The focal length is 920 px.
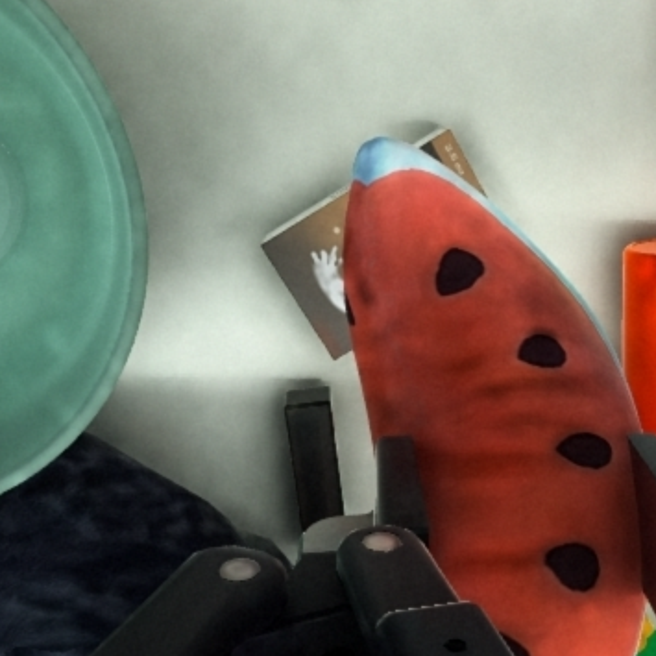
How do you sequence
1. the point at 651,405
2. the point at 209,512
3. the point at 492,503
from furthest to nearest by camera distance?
the point at 651,405, the point at 209,512, the point at 492,503

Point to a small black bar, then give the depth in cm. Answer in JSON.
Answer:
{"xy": [322, 470], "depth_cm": 33.6}

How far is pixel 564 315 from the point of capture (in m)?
0.172

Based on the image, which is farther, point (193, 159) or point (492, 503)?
point (193, 159)

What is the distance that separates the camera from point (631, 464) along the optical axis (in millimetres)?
156

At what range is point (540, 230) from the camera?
334 mm

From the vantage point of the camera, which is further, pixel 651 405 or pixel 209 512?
pixel 651 405

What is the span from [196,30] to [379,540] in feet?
0.787

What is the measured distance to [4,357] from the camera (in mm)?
316

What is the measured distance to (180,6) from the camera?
315 mm

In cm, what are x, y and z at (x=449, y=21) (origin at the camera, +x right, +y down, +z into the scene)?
(4.2, -10.4, 31.6)

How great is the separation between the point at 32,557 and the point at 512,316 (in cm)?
17.7

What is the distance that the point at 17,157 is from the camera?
31.7 cm

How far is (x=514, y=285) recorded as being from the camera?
0.557 feet

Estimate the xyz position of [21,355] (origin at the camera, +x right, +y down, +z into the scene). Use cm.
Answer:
(-10.1, 1.0, 31.3)

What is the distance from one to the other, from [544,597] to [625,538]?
0.059ft

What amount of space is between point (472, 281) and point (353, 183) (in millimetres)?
34

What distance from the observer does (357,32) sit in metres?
0.317
